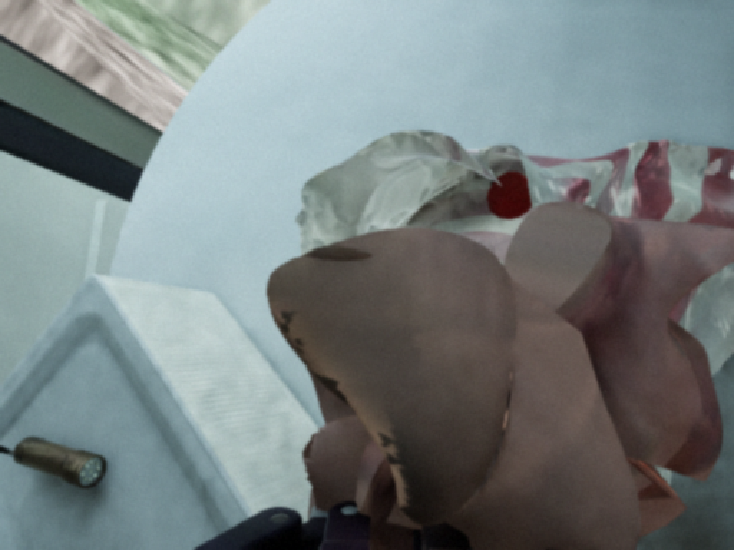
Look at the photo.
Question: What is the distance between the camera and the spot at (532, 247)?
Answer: Estimated at 20.5 centimeters.

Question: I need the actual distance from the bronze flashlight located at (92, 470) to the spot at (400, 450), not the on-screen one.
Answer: About 39.8 centimeters apart.

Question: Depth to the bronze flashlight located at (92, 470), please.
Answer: 40.8 centimeters.

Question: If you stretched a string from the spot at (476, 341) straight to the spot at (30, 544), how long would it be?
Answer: I get 51.3 centimeters.

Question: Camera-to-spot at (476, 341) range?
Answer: It's 12.7 centimeters away.

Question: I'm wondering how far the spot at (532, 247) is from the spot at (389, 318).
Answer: It's about 10.0 centimeters.

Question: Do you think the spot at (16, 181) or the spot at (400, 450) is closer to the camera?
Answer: The spot at (400, 450) is closest.

